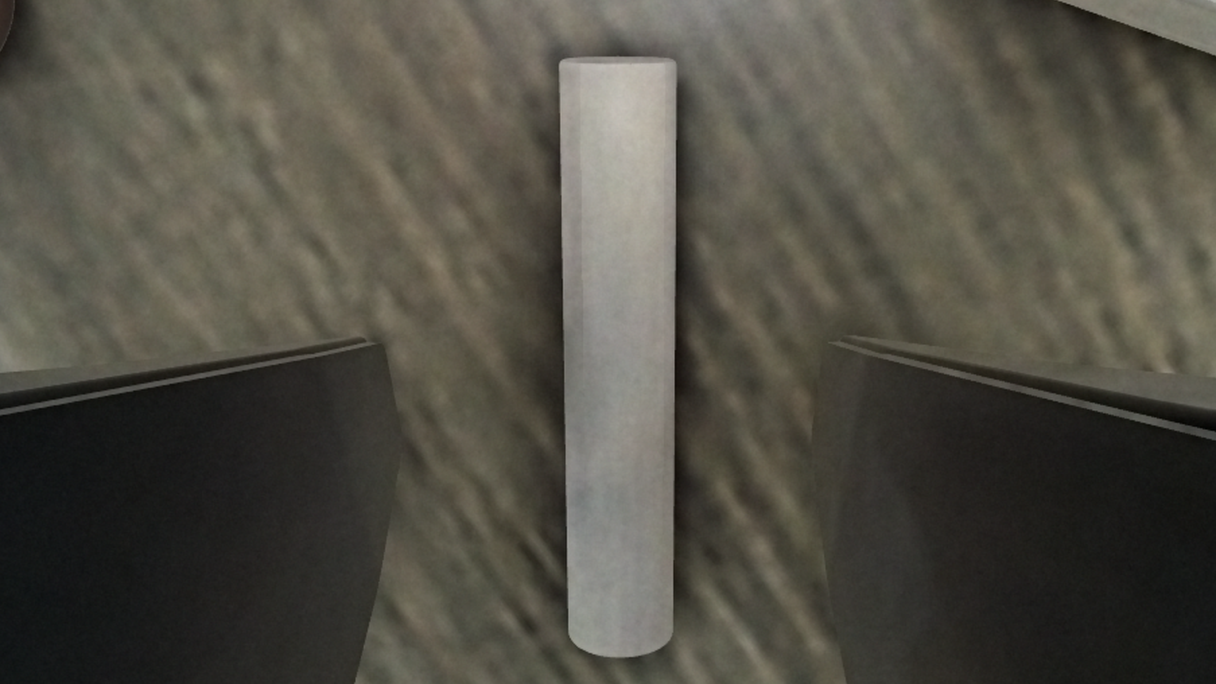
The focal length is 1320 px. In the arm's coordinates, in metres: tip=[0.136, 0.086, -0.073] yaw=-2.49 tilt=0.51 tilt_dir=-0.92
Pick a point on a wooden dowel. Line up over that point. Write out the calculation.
Wooden dowel: pixel (606, 181)
Going straight down, the gripper lands at: (608, 357)
Gap right in the image ≈ 0.001 m
Gap up in the image ≈ 0.016 m
Image right, in the arm's axes = (cos(yaw), sin(yaw)) = (cos(-2.49), sin(-2.49)) = (-0.795, -0.606)
Image up, in the arm's axes = (-sin(yaw), cos(yaw)) = (0.606, -0.795)
Move = gap right × image right + gap up × image up = 0.001 × (-0.795, -0.606) + 0.016 × (0.606, -0.795) = (0.009, -0.013) m
Goal = tip + move = (0.136, 0.086) + (0.009, -0.013) = (0.145, 0.073) m
Length of the move = √(0.009² + (-0.013)²) = 0.016 m
Lined up already (within 0.02 m)? 0.016 < 0.02, so yes
